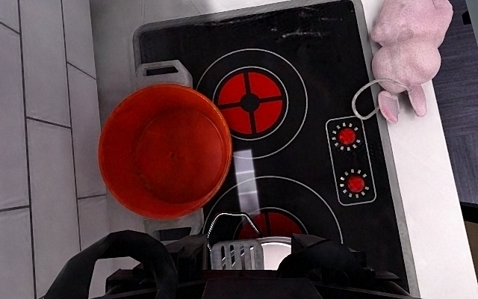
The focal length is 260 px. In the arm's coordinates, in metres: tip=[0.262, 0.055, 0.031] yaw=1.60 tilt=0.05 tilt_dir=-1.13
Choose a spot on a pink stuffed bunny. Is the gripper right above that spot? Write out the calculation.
Pink stuffed bunny: at (402, 45)
Where the gripper would land: (250, 226)
Offset right in the image ≈ 0.108 m
Offset up in the image ≈ 0.130 m
Image right, in the arm's axes = (cos(yaw), sin(yaw)) = (cos(1.60), sin(1.60)) = (-0.029, 1.000)
Image up, in the arm's axes = (-sin(yaw), cos(yaw)) = (-1.000, -0.029)
Move = offset right × image right + offset up × image up = 0.108 × (-0.029, 1.000) + 0.130 × (-1.000, -0.029) = (-0.133, 0.104) m
New position = tip + move = (0.262, 0.055) + (-0.133, 0.104) = (0.129, 0.159) m
Distance to move = √((-0.133)² + 0.104²) = 0.169 m
Lined up (within 0.02 m)? 0.169 ≥ 0.02, so no
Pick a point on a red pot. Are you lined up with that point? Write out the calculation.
Red pot: at (154, 129)
Where the gripper would land: (250, 226)
Offset right in the image ≈ -0.075 m
Offset up in the image ≈ 0.074 m
Image right, in the arm's axes = (cos(yaw), sin(yaw)) = (cos(1.60), sin(1.60)) = (-0.029, 1.000)
Image up, in the arm's axes = (-sin(yaw), cos(yaw)) = (-1.000, -0.029)
Move = offset right × image right + offset up × image up = -0.075 × (-0.029, 1.000) + 0.074 × (-1.000, -0.029) = (-0.072, -0.077) m
New position = tip + move = (0.262, 0.055) + (-0.072, -0.077) = (0.190, -0.022) m
Distance to move = √((-0.072)² + (-0.077)²) = 0.105 m
Lined up (within 0.02 m)? 0.105 ≥ 0.02, so no
